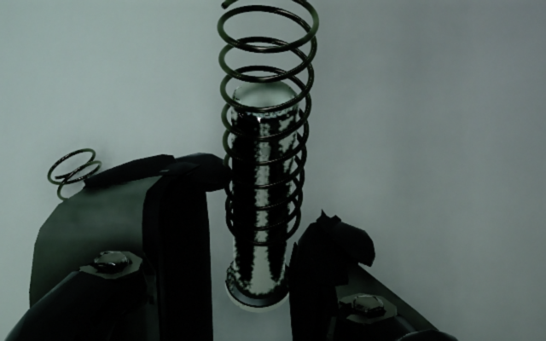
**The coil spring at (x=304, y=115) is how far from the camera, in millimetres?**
106

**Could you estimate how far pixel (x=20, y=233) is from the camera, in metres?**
0.194

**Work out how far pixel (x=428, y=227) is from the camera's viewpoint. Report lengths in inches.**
6.9

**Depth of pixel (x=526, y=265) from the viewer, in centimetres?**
16.9

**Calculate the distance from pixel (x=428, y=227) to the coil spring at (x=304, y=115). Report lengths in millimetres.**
83

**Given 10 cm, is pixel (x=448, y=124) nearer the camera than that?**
no

